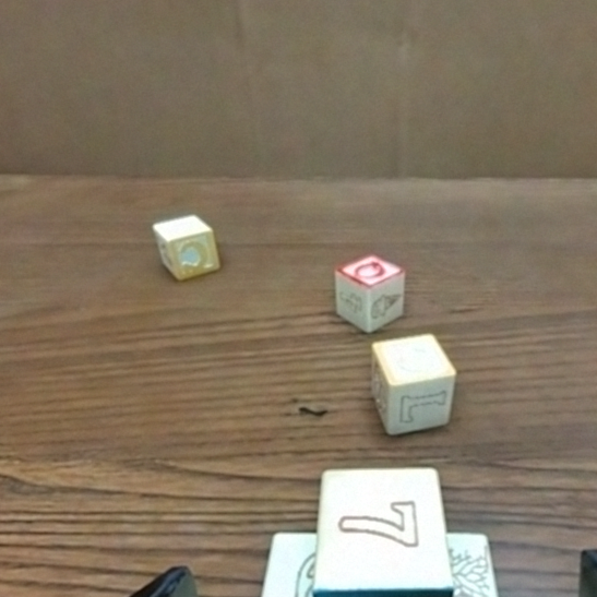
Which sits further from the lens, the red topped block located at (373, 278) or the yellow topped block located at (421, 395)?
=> Farther: the red topped block
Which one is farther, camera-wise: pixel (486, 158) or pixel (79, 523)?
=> That's pixel (486, 158).
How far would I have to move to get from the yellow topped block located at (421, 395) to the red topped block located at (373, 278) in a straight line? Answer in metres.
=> My estimate is 0.087 metres.
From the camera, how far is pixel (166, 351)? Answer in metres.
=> Its depth is about 0.266 metres.
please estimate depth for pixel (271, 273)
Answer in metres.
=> Around 0.334 metres.
